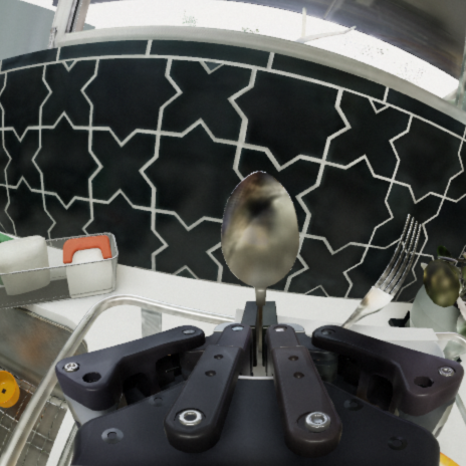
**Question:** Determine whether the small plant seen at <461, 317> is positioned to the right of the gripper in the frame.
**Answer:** Yes

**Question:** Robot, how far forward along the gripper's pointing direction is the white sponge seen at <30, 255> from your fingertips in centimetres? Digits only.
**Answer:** 7.2

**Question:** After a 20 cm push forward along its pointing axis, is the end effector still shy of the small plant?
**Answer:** No

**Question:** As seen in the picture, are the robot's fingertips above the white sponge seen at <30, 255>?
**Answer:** No

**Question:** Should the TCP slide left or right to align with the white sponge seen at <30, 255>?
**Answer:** left

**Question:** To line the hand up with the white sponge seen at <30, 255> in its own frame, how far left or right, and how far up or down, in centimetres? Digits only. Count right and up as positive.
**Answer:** (-27.0, 1.7)

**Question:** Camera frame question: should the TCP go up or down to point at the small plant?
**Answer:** down

